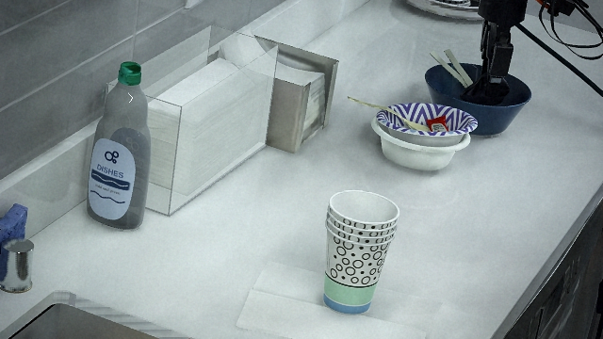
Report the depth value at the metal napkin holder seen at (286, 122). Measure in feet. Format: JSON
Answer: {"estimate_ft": 8.4}
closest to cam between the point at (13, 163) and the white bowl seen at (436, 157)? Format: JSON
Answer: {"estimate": "point at (13, 163)"}
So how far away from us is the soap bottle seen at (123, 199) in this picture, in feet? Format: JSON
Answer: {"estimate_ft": 7.4}
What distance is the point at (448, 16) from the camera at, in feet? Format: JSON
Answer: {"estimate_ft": 10.6}
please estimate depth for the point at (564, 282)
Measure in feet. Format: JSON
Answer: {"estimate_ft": 8.3}
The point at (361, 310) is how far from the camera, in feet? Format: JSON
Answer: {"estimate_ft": 7.1}
